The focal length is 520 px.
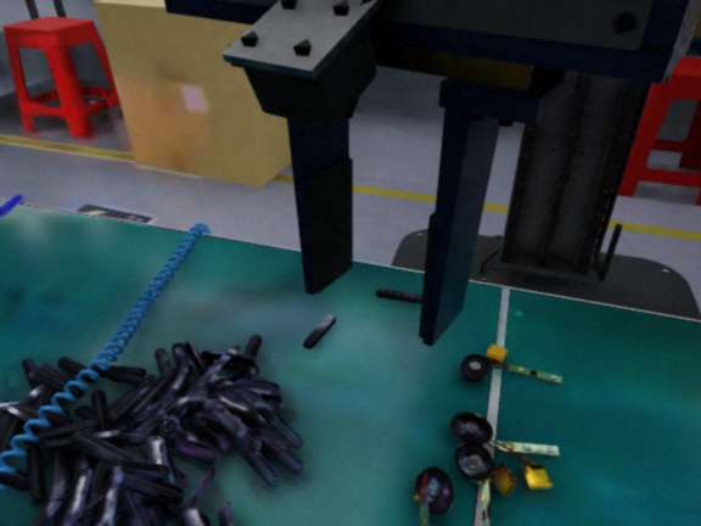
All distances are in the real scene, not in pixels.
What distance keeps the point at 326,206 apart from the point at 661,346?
200 mm

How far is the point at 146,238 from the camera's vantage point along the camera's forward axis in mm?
367

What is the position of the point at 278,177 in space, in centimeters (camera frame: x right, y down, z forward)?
(-29.1, -34.6, 212.0)

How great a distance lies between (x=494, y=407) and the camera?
24.0 centimetres

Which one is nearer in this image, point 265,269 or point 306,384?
point 306,384

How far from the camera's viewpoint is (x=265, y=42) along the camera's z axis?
123 millimetres

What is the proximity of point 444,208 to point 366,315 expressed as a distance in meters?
0.147

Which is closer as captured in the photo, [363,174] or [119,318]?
[119,318]

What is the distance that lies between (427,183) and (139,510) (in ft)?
6.422

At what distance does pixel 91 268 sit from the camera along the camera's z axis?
13.29 inches

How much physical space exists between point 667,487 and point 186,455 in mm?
196

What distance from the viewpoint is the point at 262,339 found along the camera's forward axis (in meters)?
0.281

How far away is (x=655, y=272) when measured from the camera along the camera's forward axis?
0.921 metres

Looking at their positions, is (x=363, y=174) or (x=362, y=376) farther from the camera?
(x=363, y=174)

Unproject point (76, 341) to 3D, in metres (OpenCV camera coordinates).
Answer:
(-0.145, 0.042, 0.282)

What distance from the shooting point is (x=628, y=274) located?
91.6cm

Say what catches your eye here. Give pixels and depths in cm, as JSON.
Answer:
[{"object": "dark elongated cylinder", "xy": [272, 417], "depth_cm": 22.0}]

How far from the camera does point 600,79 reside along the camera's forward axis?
2.299 feet
